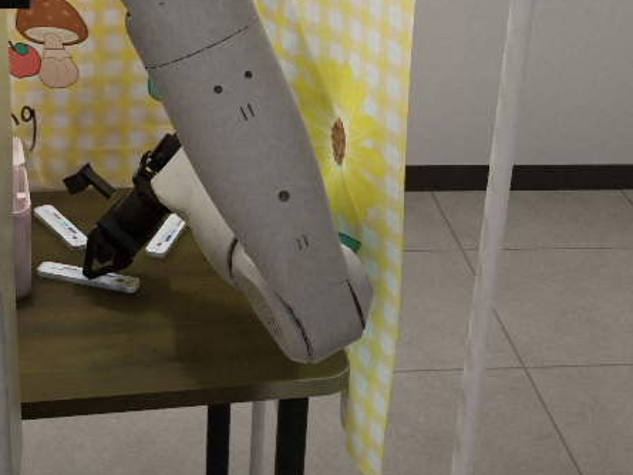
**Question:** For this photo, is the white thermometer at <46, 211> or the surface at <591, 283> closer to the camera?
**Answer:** The white thermometer at <46, 211>.

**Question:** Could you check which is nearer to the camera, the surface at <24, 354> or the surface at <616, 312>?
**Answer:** The surface at <24, 354>.

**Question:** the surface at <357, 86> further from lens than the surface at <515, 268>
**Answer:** No.

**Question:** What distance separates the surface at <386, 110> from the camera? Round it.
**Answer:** 142 centimeters.

